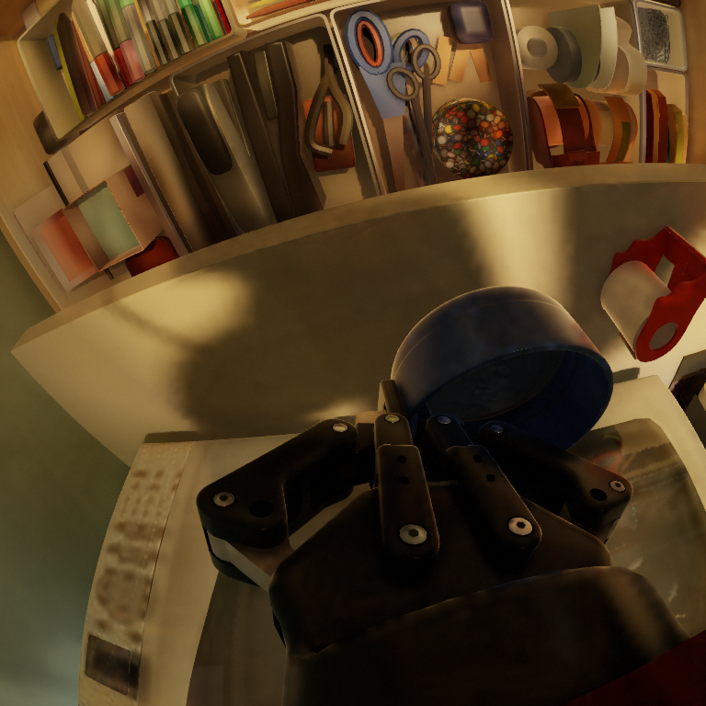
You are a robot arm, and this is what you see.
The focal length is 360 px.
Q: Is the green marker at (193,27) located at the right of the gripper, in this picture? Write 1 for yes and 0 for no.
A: 0
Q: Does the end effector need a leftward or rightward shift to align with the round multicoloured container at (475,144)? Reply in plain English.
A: Relative to the end effector, the round multicoloured container falls on the right.
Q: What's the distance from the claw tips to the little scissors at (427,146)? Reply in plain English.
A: The straight-line distance between the gripper tips and the little scissors at (427,146) is 26.9 cm.
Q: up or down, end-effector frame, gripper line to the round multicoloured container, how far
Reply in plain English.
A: The gripper-frame vertical offset from the gripper line to the round multicoloured container comes out to 16.8 cm up.
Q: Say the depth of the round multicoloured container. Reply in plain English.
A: The distance from the camera to the round multicoloured container comes out to 29.8 cm.
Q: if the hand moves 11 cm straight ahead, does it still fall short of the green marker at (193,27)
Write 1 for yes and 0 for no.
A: 1
